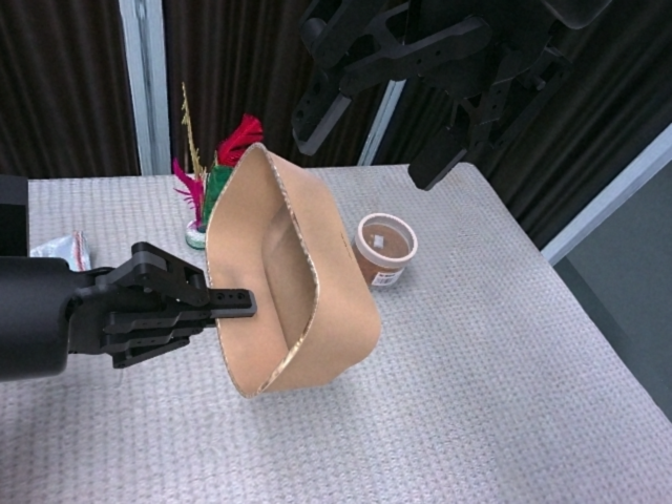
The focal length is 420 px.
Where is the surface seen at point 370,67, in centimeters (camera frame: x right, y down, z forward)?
(1.5, -8.1, 18.5)

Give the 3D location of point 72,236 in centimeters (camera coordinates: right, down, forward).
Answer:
(-29.2, -1.7, 47.1)

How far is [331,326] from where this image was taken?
0.248 metres

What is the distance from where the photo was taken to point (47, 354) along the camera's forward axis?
24.1cm

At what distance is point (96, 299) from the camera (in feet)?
0.831

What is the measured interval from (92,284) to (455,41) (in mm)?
238

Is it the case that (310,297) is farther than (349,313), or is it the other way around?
(310,297)

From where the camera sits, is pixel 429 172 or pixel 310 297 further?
pixel 310 297

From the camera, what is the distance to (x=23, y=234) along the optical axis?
27.7 centimetres

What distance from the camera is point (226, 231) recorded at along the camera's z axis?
1.202 ft

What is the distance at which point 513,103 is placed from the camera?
24.7 centimetres

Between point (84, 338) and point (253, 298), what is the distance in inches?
4.64

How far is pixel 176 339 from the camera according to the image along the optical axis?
1.063 feet

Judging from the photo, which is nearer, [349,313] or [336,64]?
[336,64]

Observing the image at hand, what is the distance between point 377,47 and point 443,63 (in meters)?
0.032

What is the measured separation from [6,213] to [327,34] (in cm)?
22.8

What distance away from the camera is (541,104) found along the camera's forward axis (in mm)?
243

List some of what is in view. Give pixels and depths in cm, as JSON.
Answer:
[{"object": "colourful feather shuttlecock", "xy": [203, 216], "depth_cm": 51.6}, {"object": "light brown box", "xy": [254, 239], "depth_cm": 38.2}]
